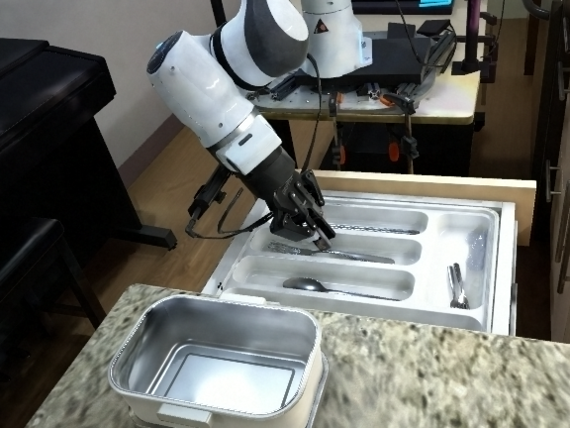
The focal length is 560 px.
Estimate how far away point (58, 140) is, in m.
1.540
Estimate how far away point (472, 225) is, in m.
0.853
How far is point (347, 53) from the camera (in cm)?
125.0
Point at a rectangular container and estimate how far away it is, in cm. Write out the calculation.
Pixel: (231, 379)
Edge pixels: (111, 360), (321, 360)
Apparent size = 321 - 111 = 210 px
Actual size ≈ 19.8 cm
Distance = focal length * actual size / apparent size = 560 * 19.8 / 210 = 52.8 cm
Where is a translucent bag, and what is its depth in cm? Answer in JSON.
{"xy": [474, 264], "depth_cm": 80.1}
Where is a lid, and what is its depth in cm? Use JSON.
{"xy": [314, 415], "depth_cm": 51.1}
